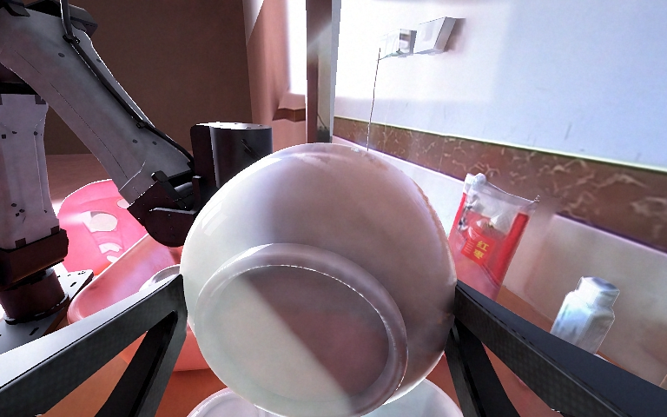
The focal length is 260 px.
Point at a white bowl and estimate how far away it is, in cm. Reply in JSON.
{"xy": [289, 254], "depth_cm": 7.0}
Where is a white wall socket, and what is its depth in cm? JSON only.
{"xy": [392, 42], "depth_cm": 74.0}
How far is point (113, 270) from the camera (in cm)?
35.7
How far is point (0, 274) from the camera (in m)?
0.343
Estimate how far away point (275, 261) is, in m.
0.071
